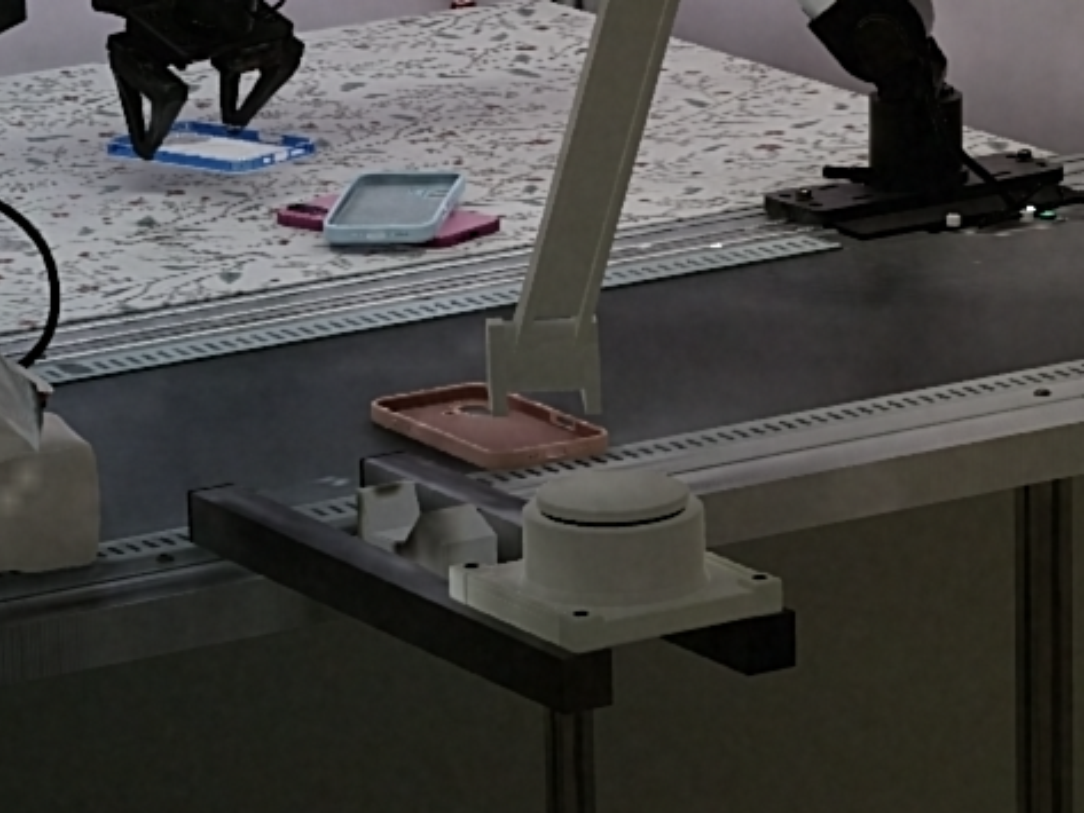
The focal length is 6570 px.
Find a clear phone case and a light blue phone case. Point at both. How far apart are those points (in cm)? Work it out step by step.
Clear phone case: at (237, 152), depth ≈ 450.8 cm
Light blue phone case: at (379, 211), depth ≈ 438.5 cm
Difference across the image ≈ 10.6 cm
Depth difference = 450.8 − 438.5 = 12.3 cm
Distance = √(difference across the image² + depth difference²) = √(10.6² + 12.3²) = 16.2 cm
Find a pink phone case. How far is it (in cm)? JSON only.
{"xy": [496, 443], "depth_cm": 384.0}
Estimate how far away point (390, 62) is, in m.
4.90
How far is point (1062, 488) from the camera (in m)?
4.61
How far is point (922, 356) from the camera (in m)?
4.01
